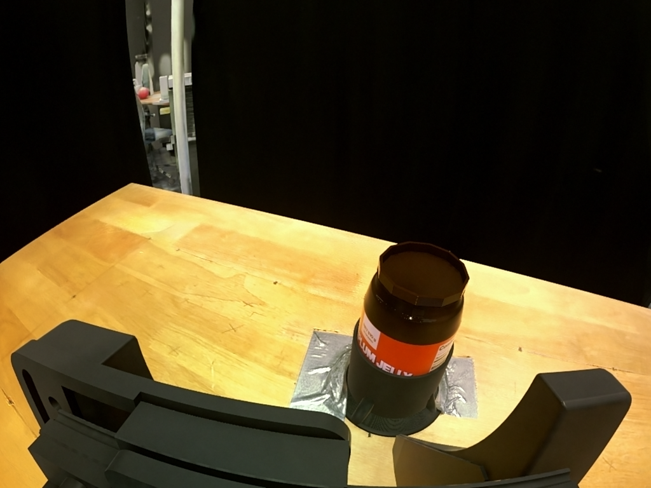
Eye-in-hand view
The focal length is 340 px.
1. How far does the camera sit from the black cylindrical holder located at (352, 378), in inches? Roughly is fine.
10 inches
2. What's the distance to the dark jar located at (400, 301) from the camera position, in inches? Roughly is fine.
8 inches
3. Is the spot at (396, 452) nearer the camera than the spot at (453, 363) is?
yep
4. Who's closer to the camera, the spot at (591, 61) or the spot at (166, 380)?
the spot at (166, 380)
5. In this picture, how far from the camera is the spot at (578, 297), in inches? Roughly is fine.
15 inches
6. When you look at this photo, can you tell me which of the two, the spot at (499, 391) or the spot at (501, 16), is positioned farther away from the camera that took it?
the spot at (501, 16)
